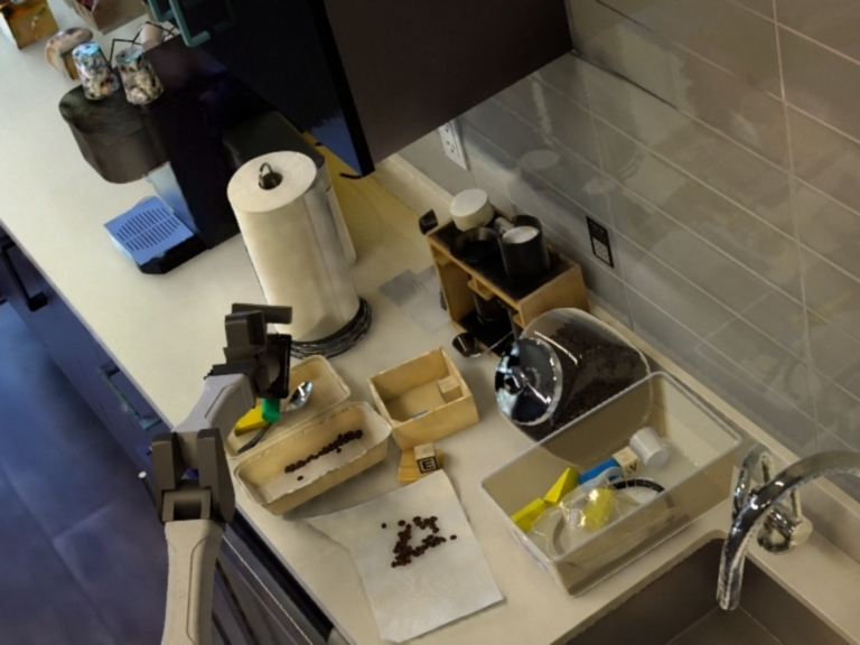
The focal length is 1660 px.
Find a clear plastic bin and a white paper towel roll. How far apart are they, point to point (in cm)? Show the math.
Clear plastic bin: pixel (531, 476), depth ~ 236.3 cm
White paper towel roll: pixel (291, 216), depth ~ 257.8 cm
Gap in the image plane ~ 52.6 cm
Depth gap = 257.8 - 236.3 = 21.5 cm
Straight-line distance = sqrt(gap in the image plane**2 + depth gap**2) = sqrt(52.6**2 + 21.5**2) = 56.8 cm
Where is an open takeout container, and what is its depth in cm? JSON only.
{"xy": [333, 411], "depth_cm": 260.7}
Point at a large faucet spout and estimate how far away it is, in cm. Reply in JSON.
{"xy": [810, 471], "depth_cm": 186.3}
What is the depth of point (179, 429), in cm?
222.2
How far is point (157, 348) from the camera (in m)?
2.88
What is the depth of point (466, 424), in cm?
256.3
